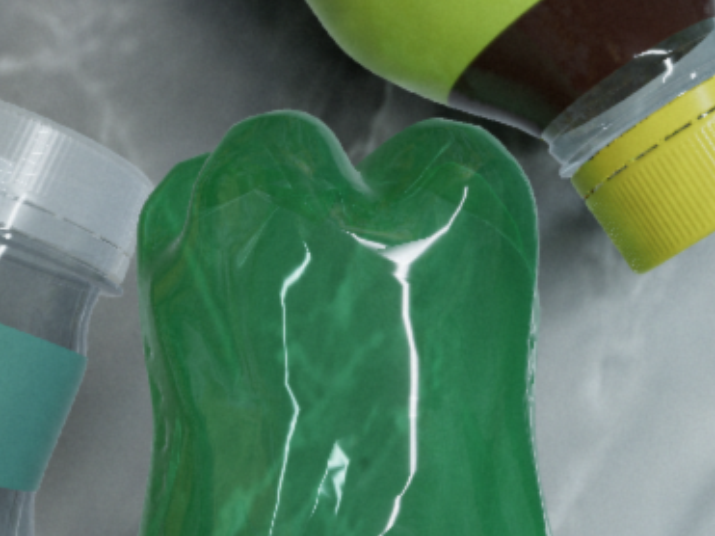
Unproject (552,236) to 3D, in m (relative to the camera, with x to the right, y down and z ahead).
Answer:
(0.034, -0.006, 0.195)

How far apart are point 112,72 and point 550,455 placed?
102 mm

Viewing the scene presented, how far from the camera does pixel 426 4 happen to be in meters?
0.149

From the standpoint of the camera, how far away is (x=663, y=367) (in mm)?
192

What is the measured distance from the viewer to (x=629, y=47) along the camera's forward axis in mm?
150

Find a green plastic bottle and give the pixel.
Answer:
(324, 394)

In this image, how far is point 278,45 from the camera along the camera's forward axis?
0.199 m

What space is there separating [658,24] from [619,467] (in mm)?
77

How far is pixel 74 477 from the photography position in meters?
0.185

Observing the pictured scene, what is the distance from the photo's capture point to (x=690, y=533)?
0.615 feet

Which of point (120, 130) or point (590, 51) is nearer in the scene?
point (590, 51)

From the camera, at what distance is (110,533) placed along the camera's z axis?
0.183 meters

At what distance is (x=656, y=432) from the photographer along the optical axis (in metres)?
0.190

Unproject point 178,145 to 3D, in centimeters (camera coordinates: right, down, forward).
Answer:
(-3.2, -2.2, 19.5)

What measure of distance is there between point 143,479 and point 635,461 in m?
0.083

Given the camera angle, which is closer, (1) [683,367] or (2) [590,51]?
(2) [590,51]

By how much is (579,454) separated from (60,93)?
0.110 metres
